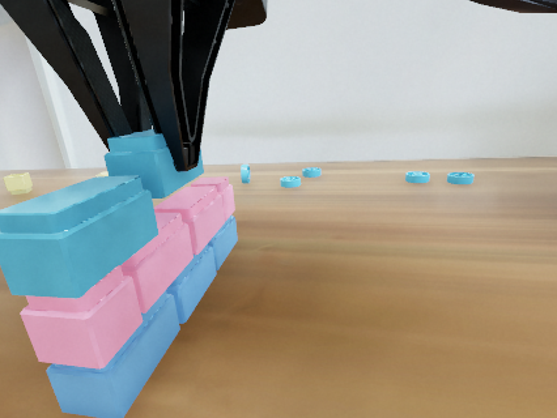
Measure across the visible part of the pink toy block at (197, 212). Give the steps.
True size: about 2.7 cm
Opposite edges: (178, 192), (216, 232)
Apparent size = sqrt((216 - 178)^2 + (232 - 192)^2) = 55 px
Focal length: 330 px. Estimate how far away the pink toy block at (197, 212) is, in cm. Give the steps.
Distance from the camera = focal length * true size / apparent size = 330 * 2.7 / 55 = 16.2 cm
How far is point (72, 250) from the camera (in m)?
0.074
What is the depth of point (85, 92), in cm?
10.5
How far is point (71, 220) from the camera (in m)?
0.076
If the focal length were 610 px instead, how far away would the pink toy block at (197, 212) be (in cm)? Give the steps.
Distance from the camera = focal length * true size / apparent size = 610 * 2.7 / 55 = 29.9 cm
